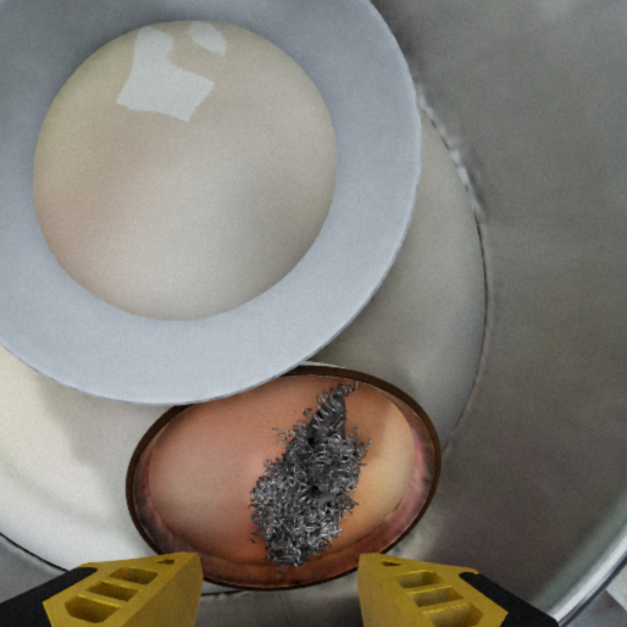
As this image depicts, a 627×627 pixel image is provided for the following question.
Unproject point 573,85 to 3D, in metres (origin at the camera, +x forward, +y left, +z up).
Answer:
(0.071, -0.072, 0.062)

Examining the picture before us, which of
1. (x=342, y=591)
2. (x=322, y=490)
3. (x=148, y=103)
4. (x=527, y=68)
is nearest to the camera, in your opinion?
(x=527, y=68)

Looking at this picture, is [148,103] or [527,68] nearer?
[527,68]

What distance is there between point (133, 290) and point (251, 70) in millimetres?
84

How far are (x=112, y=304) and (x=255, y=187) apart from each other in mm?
62

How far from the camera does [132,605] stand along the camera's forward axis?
5.5 cm

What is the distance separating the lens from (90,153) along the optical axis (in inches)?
3.86

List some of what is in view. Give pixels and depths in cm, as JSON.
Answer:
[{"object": "grey steel wool scrubber", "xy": [295, 509], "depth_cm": 13.1}, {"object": "pale blue-grey bowl", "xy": [325, 295], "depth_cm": 11.2}]

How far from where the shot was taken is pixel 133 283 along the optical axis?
0.112 meters

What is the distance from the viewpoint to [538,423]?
0.124 m

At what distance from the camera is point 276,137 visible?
0.366 ft

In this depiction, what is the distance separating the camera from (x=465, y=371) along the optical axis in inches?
6.01

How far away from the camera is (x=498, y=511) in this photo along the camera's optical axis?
5.07 inches

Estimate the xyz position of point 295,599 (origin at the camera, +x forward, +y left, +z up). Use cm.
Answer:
(15.2, 0.7, -14.7)

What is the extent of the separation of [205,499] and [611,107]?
0.191m

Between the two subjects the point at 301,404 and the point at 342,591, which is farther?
the point at 342,591

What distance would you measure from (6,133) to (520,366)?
20.4 cm

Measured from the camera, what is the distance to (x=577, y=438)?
0.109 metres
